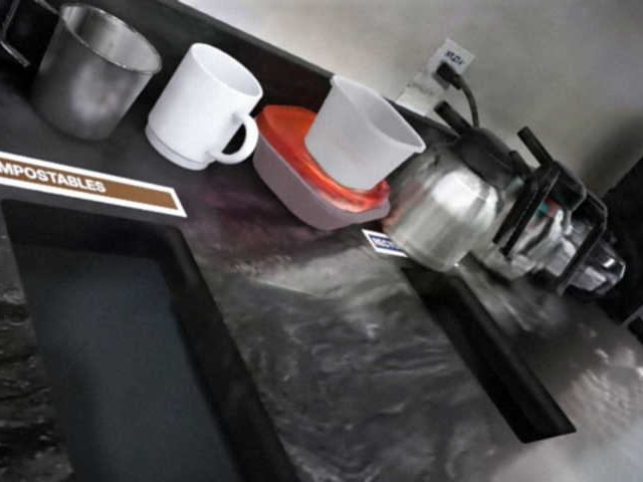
Looking at the white mug at (195, 130) and the red tub lid at (278, 119), the camera sits closer to the white mug.
Looking at the spot at (48, 146) and the grey tub at (360, 129), the camera sits closer to the spot at (48, 146).
Looking at the spot at (623, 127) and the metal mug at (94, 59), the camera sits closer to the metal mug at (94, 59).
Looking at the spot at (238, 102) and the steel pot at (430, 194), the camera sits closer to the spot at (238, 102).
Looking at the spot at (144, 329) and the spot at (38, 208), the camera sits closer to the spot at (38, 208).
Looking at the spot at (636, 348) and the spot at (234, 24), the camera sits closer to the spot at (234, 24).
In the real scene, the red tub lid at (278, 119) and the spot at (48, 146) are separated by 26.9cm, point to point.
